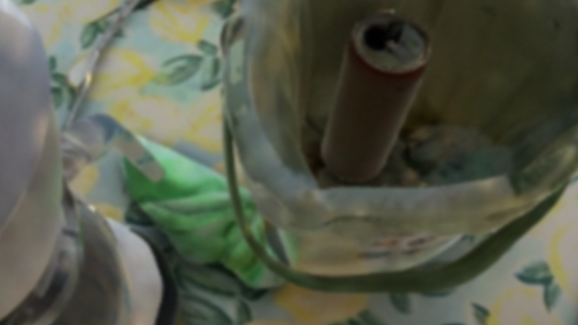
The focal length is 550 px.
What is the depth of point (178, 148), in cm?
52.5
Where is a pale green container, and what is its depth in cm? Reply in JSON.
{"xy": [465, 150], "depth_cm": 47.6}
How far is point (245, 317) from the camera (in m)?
0.428
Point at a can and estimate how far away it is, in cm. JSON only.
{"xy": [362, 122], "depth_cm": 38.0}
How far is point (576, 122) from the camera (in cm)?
34.4
